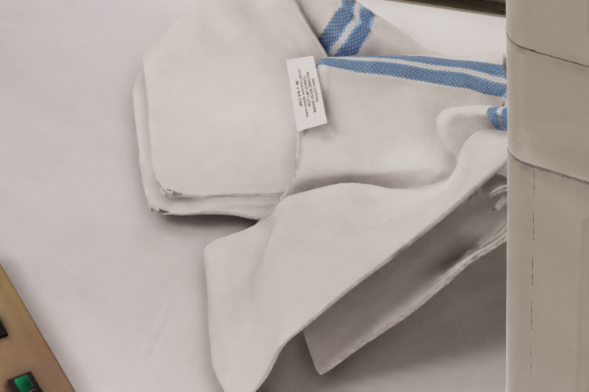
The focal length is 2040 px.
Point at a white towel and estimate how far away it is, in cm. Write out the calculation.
Position in the image: (305, 255)
Edges: (210, 342), (505, 165)
Size in the image = √((505 − 210)² + (342 − 165)²) = 344 px
True size ≈ 19.9 cm
Distance = focal length × true size ÷ size in the image = 2040 × 19.9 ÷ 344 = 118.0 cm
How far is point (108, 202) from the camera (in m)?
1.28
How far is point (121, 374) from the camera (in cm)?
116.6
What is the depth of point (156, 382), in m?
1.16
